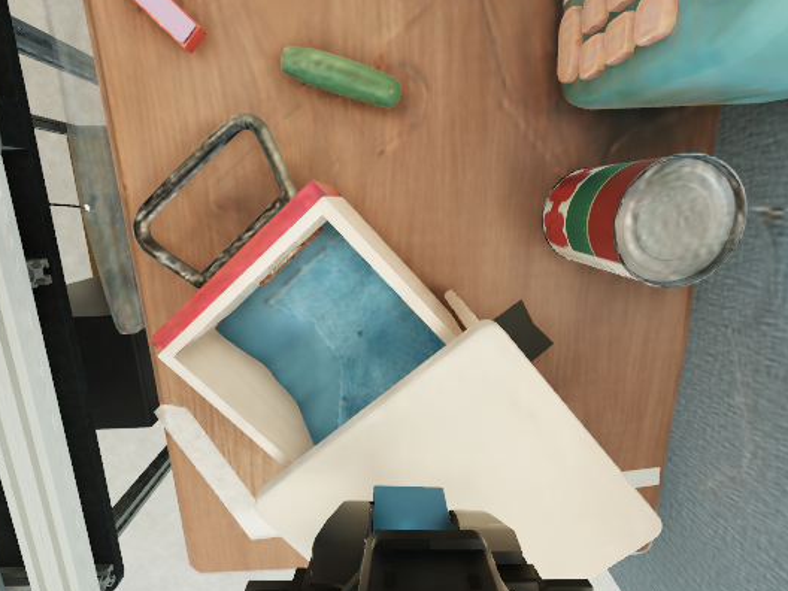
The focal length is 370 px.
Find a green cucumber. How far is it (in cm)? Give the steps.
Position in the image: (348, 79)
Endpoints: (280, 56), (399, 95)
Size in pixels = √((399 - 280)² + (95 - 56)²) = 125 px
True size ≈ 7.2 cm
Distance = focal length · true size / size in pixels = 370 · 7.2 / 125 = 21.3 cm
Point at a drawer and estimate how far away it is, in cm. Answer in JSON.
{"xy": [255, 260], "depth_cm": 17.4}
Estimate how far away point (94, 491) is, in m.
0.34
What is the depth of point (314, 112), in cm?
23.8
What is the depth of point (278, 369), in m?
0.23
